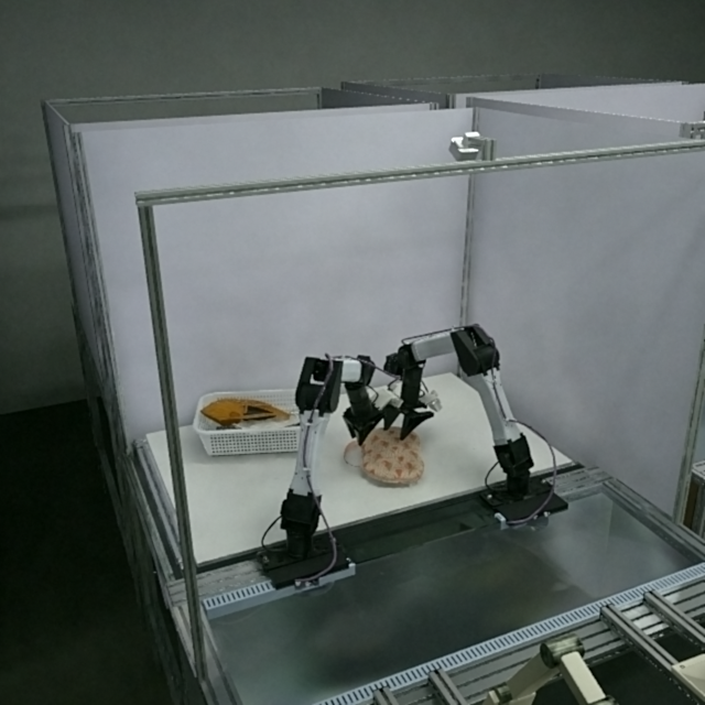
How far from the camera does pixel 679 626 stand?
156.9 centimetres

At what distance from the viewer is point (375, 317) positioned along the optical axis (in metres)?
2.607

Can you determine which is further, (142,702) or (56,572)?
(56,572)

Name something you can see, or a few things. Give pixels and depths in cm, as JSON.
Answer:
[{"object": "white plastic basket", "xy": [205, 435], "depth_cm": 222.0}, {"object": "mustard yellow garment", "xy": [221, 408], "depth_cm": 230.6}]

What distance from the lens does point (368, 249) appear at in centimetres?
250.8

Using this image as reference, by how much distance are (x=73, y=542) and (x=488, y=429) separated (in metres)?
2.056

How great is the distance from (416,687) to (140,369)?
129.3cm

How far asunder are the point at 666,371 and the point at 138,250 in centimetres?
146.3

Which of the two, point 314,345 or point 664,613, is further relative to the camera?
point 314,345

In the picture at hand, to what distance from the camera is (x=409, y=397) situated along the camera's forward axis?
223.8 cm

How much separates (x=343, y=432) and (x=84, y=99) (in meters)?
1.833

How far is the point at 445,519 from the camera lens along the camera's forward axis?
1973 mm

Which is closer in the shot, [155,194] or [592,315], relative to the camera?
[155,194]

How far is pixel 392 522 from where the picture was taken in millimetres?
1964

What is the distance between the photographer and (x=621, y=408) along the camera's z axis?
206.7 centimetres

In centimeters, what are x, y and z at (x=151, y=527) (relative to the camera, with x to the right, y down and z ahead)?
(-53.5, 46.5, 205.2)

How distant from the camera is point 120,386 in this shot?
7.565 ft

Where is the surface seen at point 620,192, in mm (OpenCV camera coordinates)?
(676, -404, 1943)
